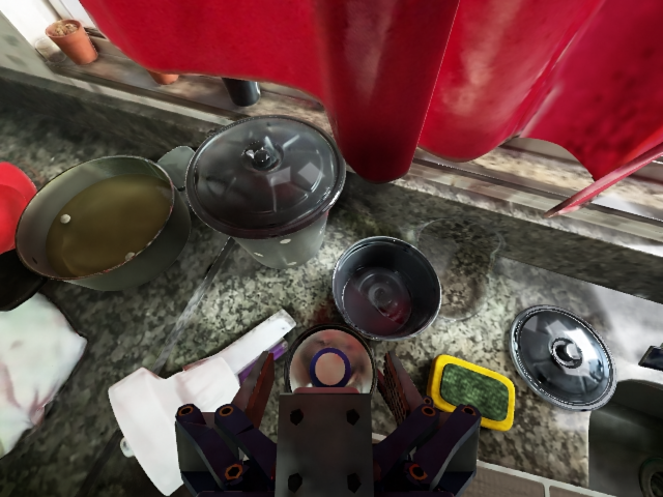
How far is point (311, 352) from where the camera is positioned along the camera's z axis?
0.193m

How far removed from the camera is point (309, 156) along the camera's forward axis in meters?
0.317

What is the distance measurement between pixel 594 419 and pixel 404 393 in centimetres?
59.3

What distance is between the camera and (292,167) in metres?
0.306

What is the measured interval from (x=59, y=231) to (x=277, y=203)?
35.4cm

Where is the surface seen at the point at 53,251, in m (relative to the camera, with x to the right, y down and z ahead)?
(-0.388, 0.004, 0.389)

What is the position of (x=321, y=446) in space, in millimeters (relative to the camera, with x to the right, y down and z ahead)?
(-3, 56, 79)

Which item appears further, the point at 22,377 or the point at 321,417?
the point at 22,377

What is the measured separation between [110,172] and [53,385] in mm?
305

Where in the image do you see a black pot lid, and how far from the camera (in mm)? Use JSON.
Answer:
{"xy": [540, 353], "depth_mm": 369}

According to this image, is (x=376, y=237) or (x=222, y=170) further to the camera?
(x=376, y=237)

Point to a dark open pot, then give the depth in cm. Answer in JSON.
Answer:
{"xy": [385, 270], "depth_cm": 43.4}

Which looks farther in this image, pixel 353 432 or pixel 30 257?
pixel 30 257

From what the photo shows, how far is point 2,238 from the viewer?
0.439 m

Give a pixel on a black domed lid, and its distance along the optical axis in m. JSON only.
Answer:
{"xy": [233, 180], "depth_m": 0.300}

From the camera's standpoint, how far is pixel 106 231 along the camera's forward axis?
0.402m

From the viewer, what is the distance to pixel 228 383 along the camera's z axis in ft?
1.047

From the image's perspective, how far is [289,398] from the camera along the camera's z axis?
0.082 metres

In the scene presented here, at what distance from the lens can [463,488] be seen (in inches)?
4.78

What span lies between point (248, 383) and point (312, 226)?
204mm
